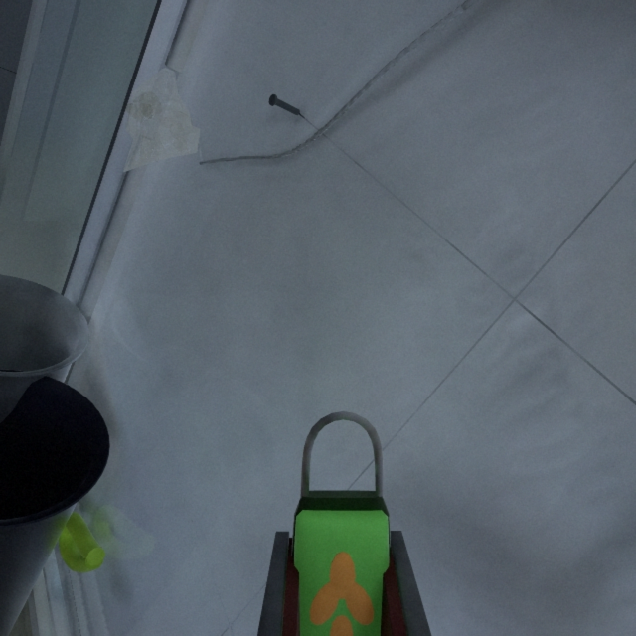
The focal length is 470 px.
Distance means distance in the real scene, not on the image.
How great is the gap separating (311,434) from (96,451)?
699mm

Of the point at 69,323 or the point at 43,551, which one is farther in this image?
the point at 69,323

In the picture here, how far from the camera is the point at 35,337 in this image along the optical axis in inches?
35.02

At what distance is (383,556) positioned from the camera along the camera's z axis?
0.362ft

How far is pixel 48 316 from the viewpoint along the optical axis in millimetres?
870

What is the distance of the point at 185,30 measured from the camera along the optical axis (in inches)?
25.85

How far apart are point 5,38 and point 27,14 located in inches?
3.74

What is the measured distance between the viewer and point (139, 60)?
2.452 ft

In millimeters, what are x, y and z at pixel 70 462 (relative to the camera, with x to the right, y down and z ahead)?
(-402, 235, 764)

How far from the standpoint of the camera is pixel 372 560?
0.359ft

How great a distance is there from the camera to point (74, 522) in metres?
0.764

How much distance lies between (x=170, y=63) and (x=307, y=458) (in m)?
0.723

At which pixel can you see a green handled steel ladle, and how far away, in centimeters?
(352, 543), 10.8 centimeters

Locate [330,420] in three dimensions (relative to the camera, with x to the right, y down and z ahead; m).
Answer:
(0.003, 0.023, 0.105)

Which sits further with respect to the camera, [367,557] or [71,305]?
[71,305]

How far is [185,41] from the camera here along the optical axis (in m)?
0.666

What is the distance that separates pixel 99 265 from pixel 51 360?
218mm

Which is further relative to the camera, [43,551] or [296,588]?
[43,551]
